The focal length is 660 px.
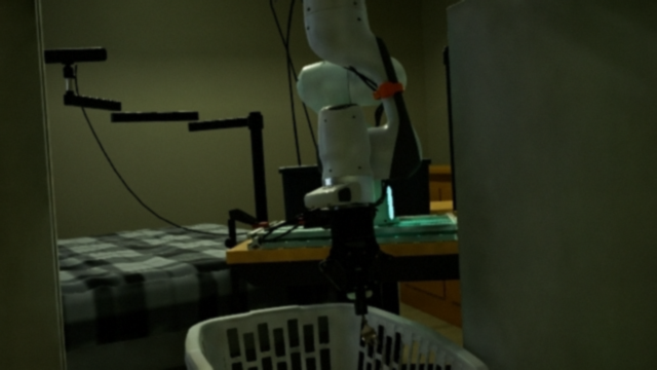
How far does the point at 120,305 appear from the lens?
1830mm

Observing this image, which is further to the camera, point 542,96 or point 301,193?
point 301,193

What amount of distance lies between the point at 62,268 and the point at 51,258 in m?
1.248

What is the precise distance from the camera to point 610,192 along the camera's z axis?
76.5 centimetres

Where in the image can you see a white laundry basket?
(347, 323)

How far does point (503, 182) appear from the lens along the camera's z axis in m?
0.963

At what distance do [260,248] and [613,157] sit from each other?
919mm

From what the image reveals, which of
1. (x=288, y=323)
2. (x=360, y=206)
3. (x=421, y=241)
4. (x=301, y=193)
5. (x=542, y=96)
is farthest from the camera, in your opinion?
(x=288, y=323)

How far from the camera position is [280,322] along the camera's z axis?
4.571 feet

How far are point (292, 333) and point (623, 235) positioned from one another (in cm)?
155.8

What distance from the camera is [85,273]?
196.4 cm

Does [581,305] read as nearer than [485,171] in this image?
Yes

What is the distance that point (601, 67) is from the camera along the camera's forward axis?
2.510 ft

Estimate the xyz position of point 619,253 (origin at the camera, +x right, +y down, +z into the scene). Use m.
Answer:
(0.336, 0.079, 0.758)

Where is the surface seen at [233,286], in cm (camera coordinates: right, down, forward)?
(-23.8, 25.4, 164.8)

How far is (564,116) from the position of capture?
830 mm

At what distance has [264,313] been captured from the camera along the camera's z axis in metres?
1.384

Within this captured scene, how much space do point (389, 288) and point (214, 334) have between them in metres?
1.327
